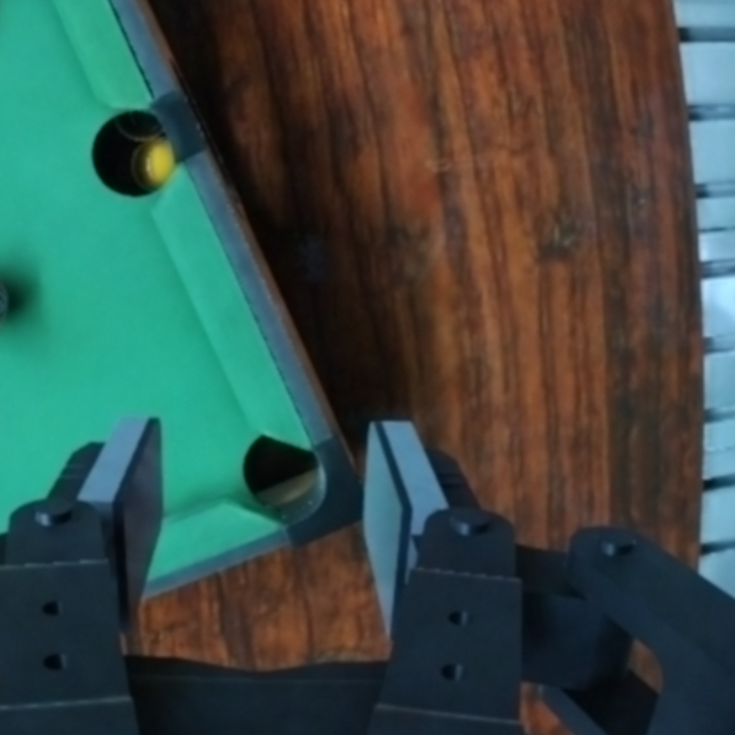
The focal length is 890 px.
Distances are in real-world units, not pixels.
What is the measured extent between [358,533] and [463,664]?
380mm

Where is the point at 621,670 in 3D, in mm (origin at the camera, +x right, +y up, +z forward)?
(35, -40, 111)

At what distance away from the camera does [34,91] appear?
0.327 metres

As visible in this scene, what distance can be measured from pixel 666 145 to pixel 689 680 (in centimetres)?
38.0

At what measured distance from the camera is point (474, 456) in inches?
17.64

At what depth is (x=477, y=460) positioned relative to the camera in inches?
17.66

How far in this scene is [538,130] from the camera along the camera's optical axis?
412 mm

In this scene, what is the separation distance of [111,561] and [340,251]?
312 mm

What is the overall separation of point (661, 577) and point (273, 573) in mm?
369

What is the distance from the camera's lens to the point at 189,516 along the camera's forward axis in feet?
1.191

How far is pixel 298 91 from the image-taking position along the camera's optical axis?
0.396m

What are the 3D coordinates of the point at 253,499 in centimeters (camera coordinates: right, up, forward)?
(-4.9, -5.7, 37.8)

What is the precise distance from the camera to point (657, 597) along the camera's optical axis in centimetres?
9.8

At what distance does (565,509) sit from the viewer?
46.1cm

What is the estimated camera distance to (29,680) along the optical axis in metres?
0.068

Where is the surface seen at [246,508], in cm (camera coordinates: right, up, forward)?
(-5.1, -5.9, 36.7)
